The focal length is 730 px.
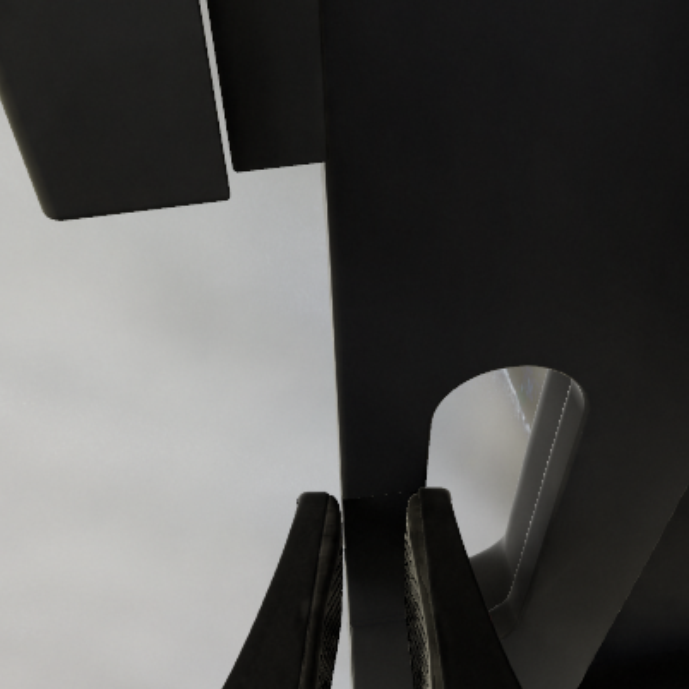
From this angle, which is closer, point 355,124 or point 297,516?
point 355,124

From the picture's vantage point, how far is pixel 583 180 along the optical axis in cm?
7.9

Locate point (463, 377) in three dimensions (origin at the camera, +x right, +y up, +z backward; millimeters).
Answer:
(16, -5, -99)

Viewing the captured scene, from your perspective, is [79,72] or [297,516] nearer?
[79,72]

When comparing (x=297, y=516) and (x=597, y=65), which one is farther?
(x=297, y=516)

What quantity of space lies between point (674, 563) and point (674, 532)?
1.8cm

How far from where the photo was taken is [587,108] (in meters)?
0.074

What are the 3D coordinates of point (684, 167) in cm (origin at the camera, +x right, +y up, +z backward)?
(3.8, 1.9, -8.0)

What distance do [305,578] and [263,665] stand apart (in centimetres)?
1.4

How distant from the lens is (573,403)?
11.2cm

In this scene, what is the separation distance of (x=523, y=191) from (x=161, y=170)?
3.8cm

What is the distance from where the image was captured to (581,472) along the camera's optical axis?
0.118 m

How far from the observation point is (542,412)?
134 mm

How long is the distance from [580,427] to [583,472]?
0.012 meters

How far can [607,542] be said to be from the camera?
0.135m

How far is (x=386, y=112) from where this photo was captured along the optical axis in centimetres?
7.2

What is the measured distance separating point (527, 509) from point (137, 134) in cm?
11.4

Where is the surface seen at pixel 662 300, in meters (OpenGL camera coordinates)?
(0.041, 0.006, -0.093)

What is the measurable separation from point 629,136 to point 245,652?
75 millimetres

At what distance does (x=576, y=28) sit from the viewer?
6.8 centimetres

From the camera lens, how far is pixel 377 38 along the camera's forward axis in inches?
2.64
